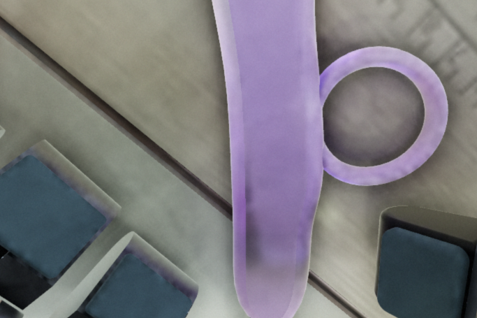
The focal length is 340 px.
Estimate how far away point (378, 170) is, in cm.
8.3
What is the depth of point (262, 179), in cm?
8.1
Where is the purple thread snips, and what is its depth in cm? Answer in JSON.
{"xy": [274, 33], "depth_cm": 6.9}
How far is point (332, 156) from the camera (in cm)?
8.2
